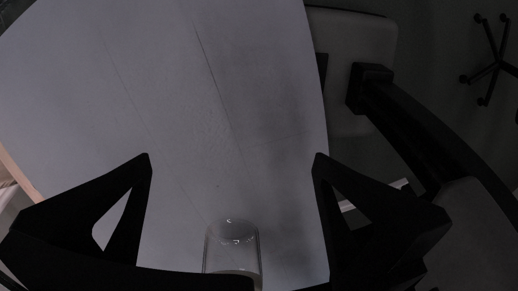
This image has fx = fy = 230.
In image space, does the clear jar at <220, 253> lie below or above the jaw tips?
Below.
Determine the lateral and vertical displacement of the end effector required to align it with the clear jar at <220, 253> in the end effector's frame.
Left: 0.5 in and down: 8.1 in.
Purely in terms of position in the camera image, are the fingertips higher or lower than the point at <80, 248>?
Higher.
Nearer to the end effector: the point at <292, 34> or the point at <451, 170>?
The point at <292, 34>.
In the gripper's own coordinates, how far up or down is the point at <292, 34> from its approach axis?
Up: 1.9 in.
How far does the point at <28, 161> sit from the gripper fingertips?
Around 15.0 in.
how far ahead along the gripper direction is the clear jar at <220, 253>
Around 2.0 in.
